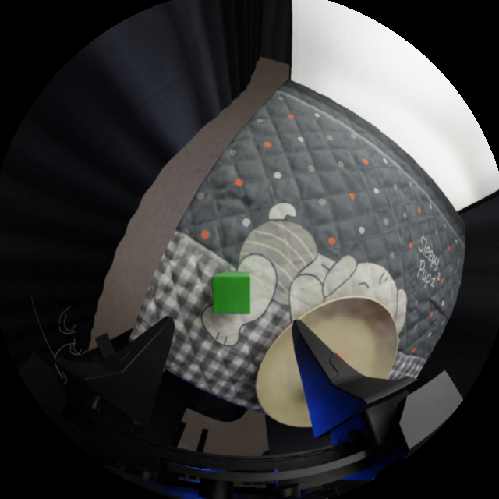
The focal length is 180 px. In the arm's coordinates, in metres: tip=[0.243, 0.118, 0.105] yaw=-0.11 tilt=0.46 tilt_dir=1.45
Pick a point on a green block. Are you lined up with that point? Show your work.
Green block: pixel (233, 288)
Going straight down, the gripper lands at: (238, 299)
Error right in the image: about 0.001 m
Error up in the image: about 0.022 m
Image right, in the arm's axes = (cos(yaw), sin(yaw)) = (cos(-0.11), sin(-0.11)) = (0.994, -0.110)
Image up, in the arm's axes = (-sin(yaw), cos(yaw)) = (0.110, 0.994)
Move = error right * image right + error up * image up = 0.001 * (0.994, -0.110) + 0.022 * (0.110, 0.994) = (0.003, 0.022) m
New position = tip + move = (0.243, 0.118) + (0.003, 0.022) = (0.246, 0.140) m
Length of the move = sqrt(0.003^2 + 0.022^2) = 0.022 m
Lined up (within 0.02 m)? 0.022 >= 0.02, so no
